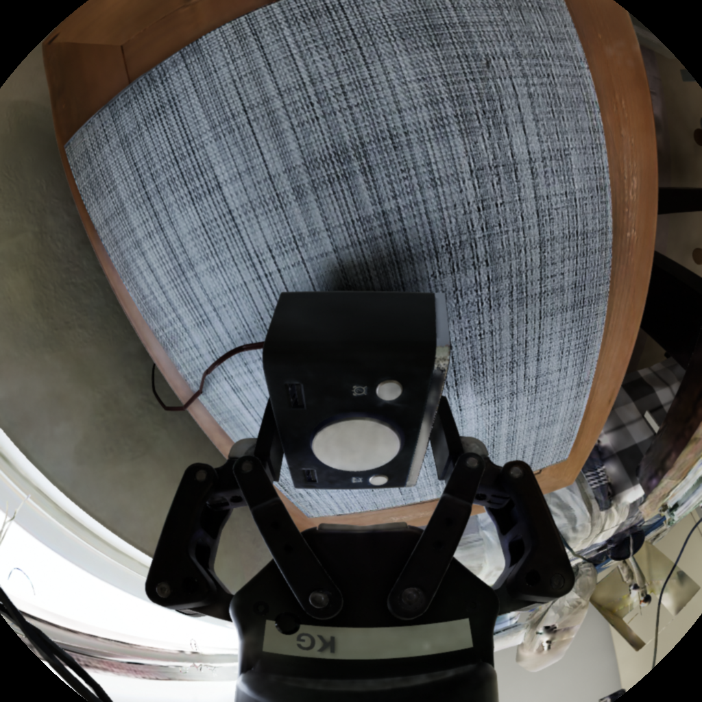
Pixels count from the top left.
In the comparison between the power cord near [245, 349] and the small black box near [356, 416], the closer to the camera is the small black box.
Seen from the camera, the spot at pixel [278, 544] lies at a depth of 76 mm.
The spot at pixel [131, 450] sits 234 mm from the camera.
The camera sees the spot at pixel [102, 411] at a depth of 210 mm.
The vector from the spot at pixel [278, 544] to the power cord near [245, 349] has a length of 121 mm.
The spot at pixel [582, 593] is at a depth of 540 mm.
